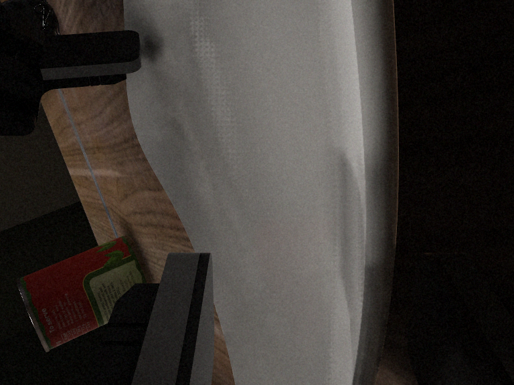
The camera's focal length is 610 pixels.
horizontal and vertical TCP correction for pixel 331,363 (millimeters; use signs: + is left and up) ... [-5, -18]
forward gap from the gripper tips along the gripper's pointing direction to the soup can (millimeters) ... 341
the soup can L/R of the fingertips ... left
